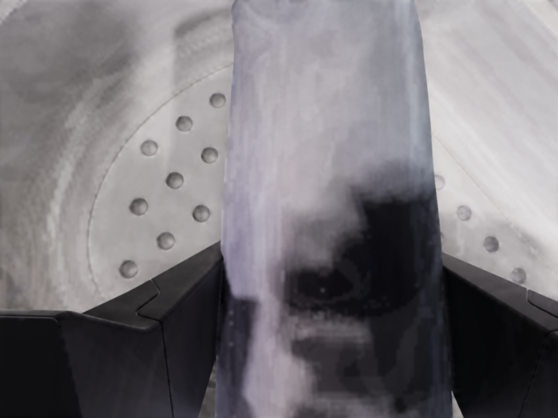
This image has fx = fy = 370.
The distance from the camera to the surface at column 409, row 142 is 8.7 cm.
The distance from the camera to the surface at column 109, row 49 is 13.2 cm.
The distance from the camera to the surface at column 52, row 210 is 13.1 cm.
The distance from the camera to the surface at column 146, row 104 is 14.4 cm.
